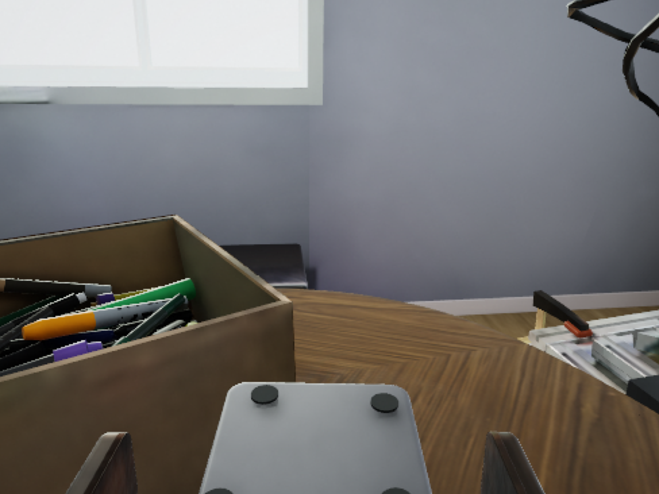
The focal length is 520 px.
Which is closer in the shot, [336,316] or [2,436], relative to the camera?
[2,436]

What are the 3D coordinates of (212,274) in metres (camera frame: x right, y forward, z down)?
(-0.081, 0.362, 0.019)

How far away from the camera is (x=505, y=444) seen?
0.123m

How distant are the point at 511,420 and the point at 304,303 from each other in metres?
0.223

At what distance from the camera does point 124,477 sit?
0.417 feet

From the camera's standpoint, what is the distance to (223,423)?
0.182m

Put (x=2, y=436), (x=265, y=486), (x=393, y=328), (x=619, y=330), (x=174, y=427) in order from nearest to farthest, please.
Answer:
1. (x=265, y=486)
2. (x=2, y=436)
3. (x=174, y=427)
4. (x=393, y=328)
5. (x=619, y=330)

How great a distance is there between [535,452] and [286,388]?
0.203 m

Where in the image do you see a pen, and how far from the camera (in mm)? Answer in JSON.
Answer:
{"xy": [153, 323], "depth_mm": 349}

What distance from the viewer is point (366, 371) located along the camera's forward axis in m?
0.403

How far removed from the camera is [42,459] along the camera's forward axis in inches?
8.97

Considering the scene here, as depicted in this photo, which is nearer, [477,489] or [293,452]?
[293,452]

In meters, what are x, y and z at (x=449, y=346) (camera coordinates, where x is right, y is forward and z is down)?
(0.100, 0.439, 0.083)

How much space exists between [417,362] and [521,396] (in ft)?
0.261

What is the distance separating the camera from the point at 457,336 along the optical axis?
17.84 inches

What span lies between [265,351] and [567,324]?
0.661 m

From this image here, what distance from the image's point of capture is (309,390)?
0.654 feet

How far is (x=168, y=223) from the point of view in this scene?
0.420 m

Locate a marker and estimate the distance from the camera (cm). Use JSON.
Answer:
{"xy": [72, 325], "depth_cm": 33.5}
